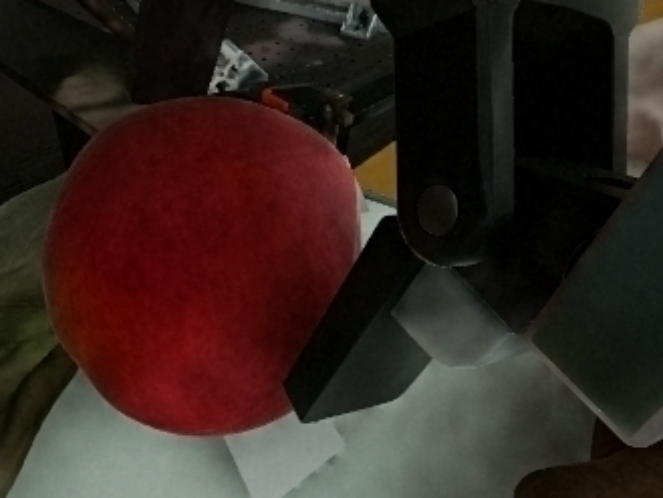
I'd like the distance from the camera to the spot at (x=59, y=271). Tell me briefly.
=> I'd estimate 9.8cm.
I'm trying to figure out if the spot at (x=113, y=398) or the spot at (x=244, y=41) is closer to the camera. Which? Tell me briefly.
=> That would be the spot at (x=113, y=398).
Say the depth of the spot at (x=643, y=41). Tell me briefly.
=> Looks like 54.4cm.
Give the depth of the spot at (x=172, y=210) relative to the camera. Tell me briefly.
=> Estimated at 9.5cm.
Which one is deeper in the image, the spot at (x=512, y=470) or the spot at (x=377, y=293)? Tell me briefly.
=> It would be the spot at (x=512, y=470).
How far are the spot at (x=643, y=41) and the spot at (x=377, y=293) from each other? Tell me briefly.
=> Approximately 58.4cm.
